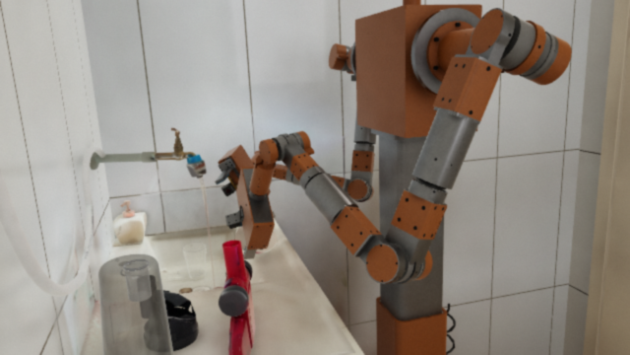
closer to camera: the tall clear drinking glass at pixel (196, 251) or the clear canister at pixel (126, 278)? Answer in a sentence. In the depth comparison of the tall clear drinking glass at pixel (196, 251) and the clear canister at pixel (126, 278), the closer one is the clear canister.
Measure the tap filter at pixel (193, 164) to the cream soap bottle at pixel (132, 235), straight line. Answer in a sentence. The distance of the tap filter at pixel (193, 164) from the cream soap bottle at pixel (132, 235) is about 0.407 m.
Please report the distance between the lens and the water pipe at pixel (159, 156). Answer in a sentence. The distance from the camera to the water pipe at pixel (159, 156) is 1.182 m.
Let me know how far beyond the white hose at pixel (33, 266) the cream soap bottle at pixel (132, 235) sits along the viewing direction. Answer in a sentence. The depth gap between the white hose at pixel (33, 266) and the farther cream soap bottle at pixel (132, 235) is 0.927 m.
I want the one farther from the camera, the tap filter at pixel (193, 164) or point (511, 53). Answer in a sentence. For the tap filter at pixel (193, 164) versus point (511, 53), the deeper object is the tap filter at pixel (193, 164).
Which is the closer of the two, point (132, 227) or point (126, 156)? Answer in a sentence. Point (132, 227) and point (126, 156) differ in depth, and the closer of them is point (126, 156).
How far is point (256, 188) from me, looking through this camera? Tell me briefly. The distance between the lens and point (256, 188) is 0.953 m.
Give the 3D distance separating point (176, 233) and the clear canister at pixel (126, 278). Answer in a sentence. Point (176, 233) and the clear canister at pixel (126, 278) are 0.837 m apart.
